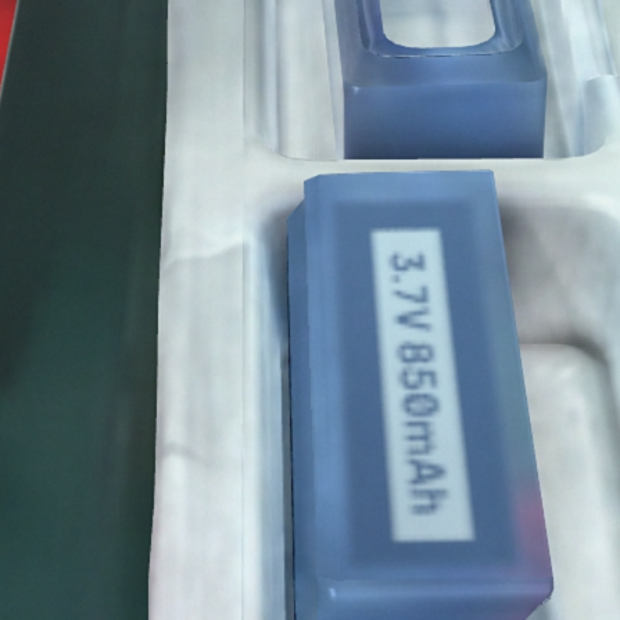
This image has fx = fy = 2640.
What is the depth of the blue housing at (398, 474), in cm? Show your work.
Actual size ≈ 2.5 cm
Endpoints: (291, 477), (537, 472)
Size in pixels = √((537 - 291)² + (477 - 472)²) = 246 px
Depth = focal length · actual size / size in pixels = 2640 · 2.5 / 246 = 26.8 cm
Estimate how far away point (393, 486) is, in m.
0.263
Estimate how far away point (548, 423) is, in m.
0.316
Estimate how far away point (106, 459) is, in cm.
31.8
